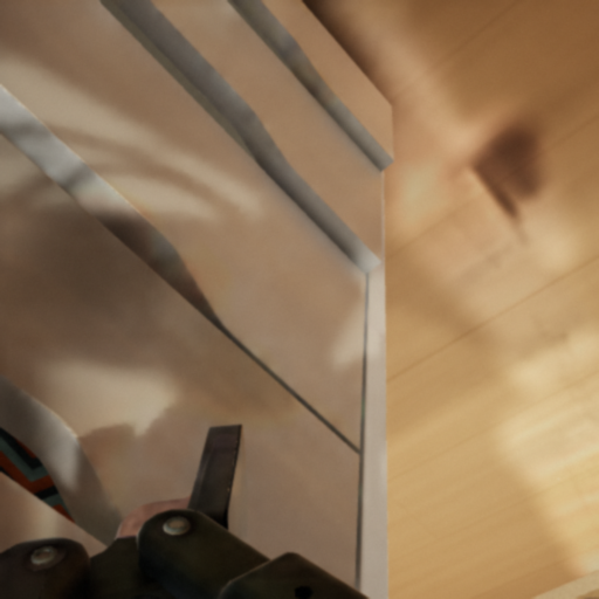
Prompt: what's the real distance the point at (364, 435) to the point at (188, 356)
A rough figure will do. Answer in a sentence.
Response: They're about 10 centimeters apart.

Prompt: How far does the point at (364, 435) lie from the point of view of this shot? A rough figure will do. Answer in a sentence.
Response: I'd say 31 centimeters.

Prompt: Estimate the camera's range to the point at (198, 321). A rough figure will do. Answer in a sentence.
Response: The point at (198, 321) sits about 26 centimeters away.

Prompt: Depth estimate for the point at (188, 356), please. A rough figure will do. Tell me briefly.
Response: 25 centimeters.

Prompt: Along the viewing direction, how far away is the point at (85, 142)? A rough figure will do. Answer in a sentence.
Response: That's 27 centimeters.

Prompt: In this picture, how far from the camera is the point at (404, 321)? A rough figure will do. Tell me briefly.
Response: About 84 centimeters.

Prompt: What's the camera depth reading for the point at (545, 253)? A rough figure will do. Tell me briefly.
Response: Roughly 78 centimeters from the viewpoint.

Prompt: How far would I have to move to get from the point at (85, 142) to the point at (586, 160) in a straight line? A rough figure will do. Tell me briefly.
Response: Estimated: 59 centimeters.

